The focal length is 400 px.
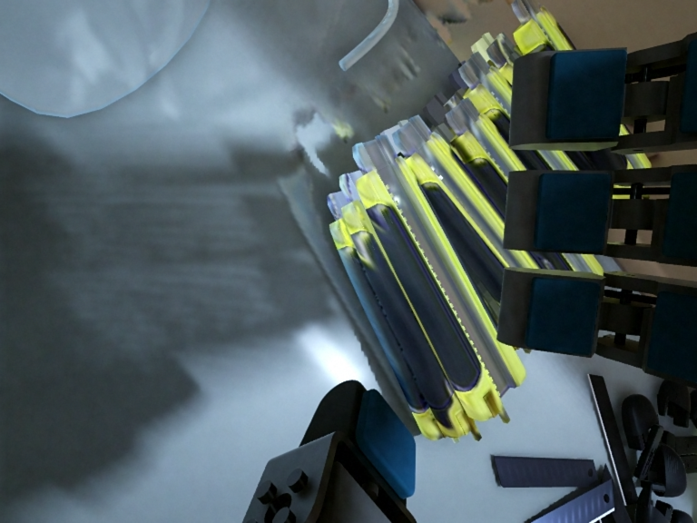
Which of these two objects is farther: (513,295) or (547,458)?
(547,458)

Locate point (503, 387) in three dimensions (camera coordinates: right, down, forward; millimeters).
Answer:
(74, 60, 194)

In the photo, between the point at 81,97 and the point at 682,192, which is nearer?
the point at 682,192

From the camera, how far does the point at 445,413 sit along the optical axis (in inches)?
7.51

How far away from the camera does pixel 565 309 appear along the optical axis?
12.1cm

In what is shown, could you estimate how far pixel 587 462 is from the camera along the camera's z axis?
275mm

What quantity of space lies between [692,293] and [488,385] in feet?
0.307

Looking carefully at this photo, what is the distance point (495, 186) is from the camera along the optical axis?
20.8 cm

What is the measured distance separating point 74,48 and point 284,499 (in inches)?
6.78

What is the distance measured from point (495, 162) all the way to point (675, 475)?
0.281 meters

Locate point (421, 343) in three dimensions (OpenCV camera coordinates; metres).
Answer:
(0.034, 0.038, 0.187)

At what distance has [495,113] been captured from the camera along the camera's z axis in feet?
0.708

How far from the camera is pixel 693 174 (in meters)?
0.102

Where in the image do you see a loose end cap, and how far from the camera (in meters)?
(640,408), 0.298 meters

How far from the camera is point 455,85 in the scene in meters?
0.255

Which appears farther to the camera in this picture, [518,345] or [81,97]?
[81,97]

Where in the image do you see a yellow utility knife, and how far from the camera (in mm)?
[425,255], 182 mm

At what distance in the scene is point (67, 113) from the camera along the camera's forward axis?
157 millimetres

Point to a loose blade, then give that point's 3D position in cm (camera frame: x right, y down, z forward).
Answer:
[605, 406], at (18.7, 10.5, 29.4)

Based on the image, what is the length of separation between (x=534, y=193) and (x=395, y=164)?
72 millimetres
